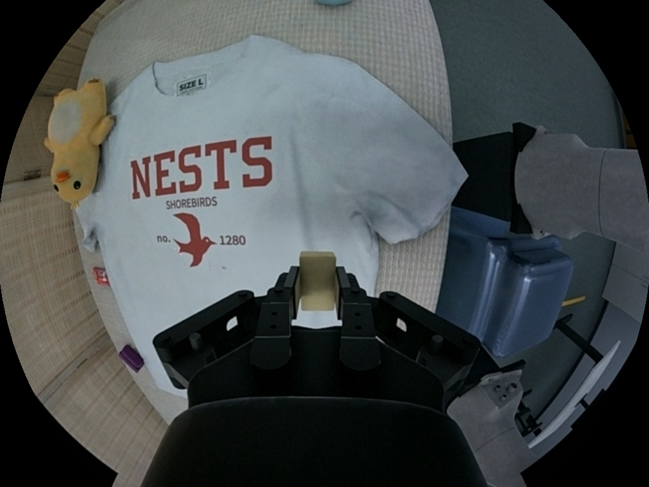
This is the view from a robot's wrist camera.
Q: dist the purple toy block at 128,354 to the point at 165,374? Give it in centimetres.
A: The distance is about 9.8 centimeters.
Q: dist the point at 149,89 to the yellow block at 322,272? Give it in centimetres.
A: The distance is about 36.5 centimeters.
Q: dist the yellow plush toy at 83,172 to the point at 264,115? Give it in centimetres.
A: The distance is about 30.6 centimeters.
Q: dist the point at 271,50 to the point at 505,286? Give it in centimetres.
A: The distance is about 51.9 centimeters.
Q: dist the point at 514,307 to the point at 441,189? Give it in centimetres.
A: The distance is about 26.5 centimeters.
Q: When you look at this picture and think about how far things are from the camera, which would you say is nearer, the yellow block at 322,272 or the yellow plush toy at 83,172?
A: the yellow block
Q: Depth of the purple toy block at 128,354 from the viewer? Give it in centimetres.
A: Estimated at 32.4 centimeters.
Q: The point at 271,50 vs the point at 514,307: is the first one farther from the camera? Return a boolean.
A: false
